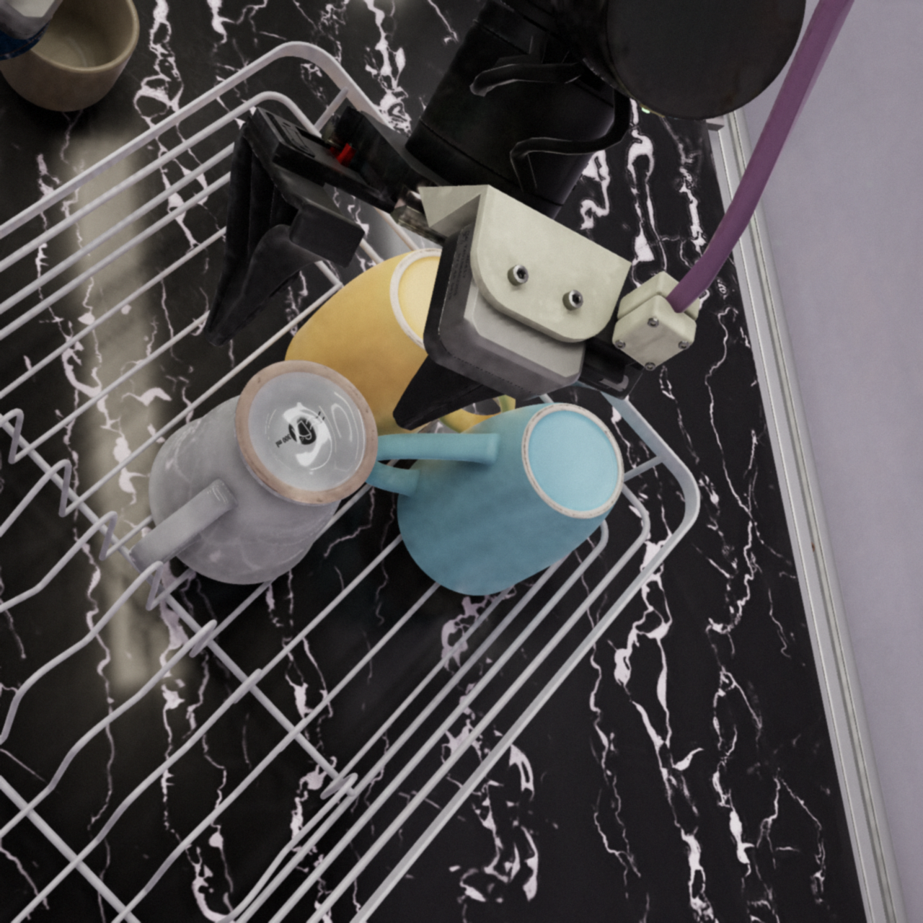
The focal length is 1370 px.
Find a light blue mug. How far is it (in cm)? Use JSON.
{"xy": [555, 483], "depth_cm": 63.1}
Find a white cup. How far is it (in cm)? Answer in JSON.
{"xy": [295, 417], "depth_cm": 59.6}
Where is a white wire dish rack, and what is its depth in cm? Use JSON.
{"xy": [202, 639], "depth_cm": 60.3}
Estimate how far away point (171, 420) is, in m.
0.692
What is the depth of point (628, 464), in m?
0.816
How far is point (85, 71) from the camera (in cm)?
66.7
